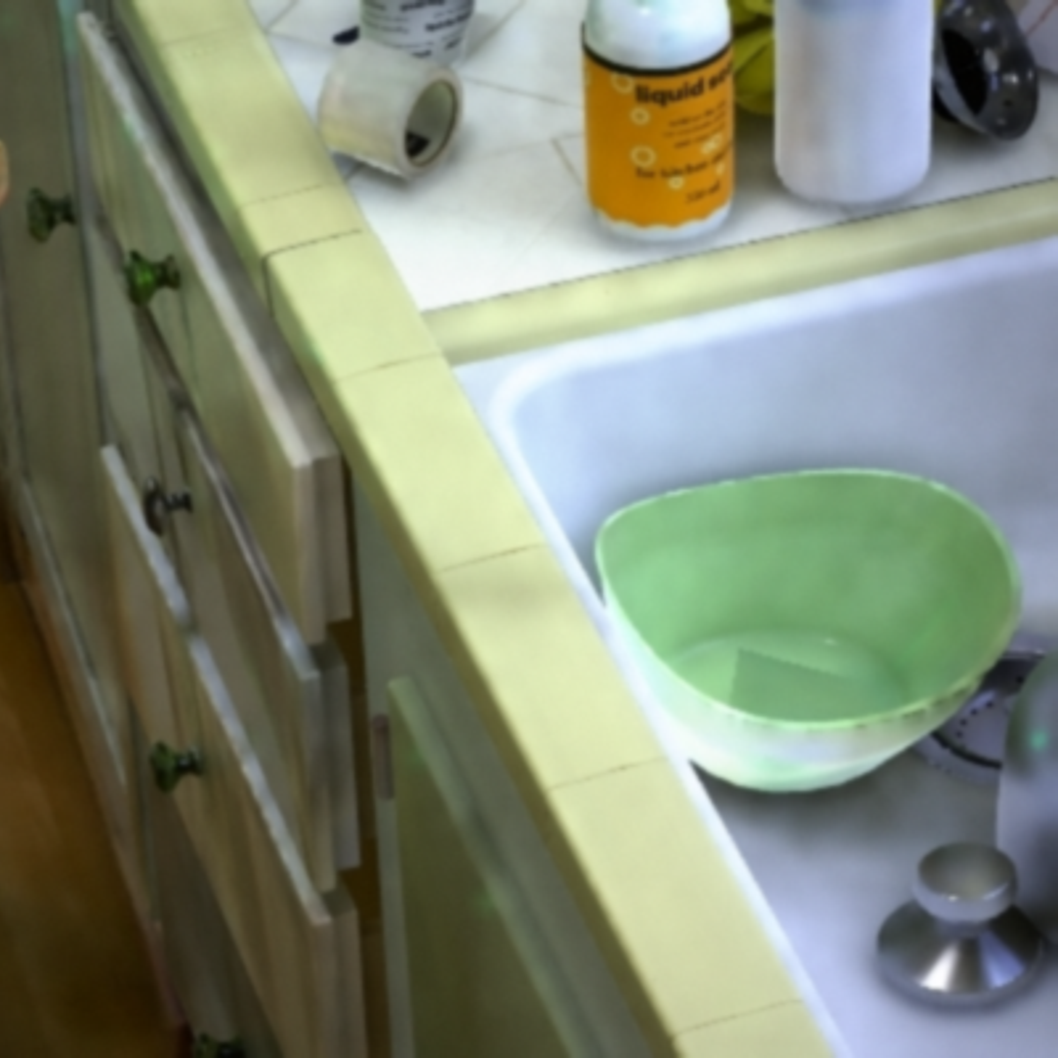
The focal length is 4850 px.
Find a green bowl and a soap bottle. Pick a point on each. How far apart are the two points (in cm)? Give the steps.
Green bowl: at (773, 683), depth ≈ 230.9 cm
Soap bottle: at (641, 80), depth ≈ 223.6 cm
Difference across the image ≈ 28.9 cm
Depth difference = 230.9 − 223.6 = 7.3 cm
Straight-line distance = √(difference across the image² + depth difference²) = √(28.9² + 7.3²) = 29.8 cm
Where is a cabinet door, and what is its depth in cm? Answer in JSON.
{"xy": [445, 855], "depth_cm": 224.4}
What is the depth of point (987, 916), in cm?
211.3
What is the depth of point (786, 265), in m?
2.290
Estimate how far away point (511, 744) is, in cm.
202.2
